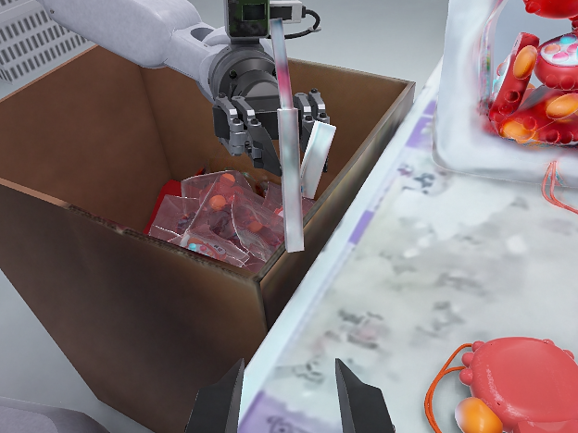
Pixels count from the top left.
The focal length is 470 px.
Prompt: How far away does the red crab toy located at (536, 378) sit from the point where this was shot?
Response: 34.7cm

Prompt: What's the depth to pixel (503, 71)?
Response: 51.0cm

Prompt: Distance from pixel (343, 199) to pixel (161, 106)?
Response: 57.2cm

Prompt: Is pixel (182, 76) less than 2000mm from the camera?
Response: yes

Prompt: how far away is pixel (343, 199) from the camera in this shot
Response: 55.5cm

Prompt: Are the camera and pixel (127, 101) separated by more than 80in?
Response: no

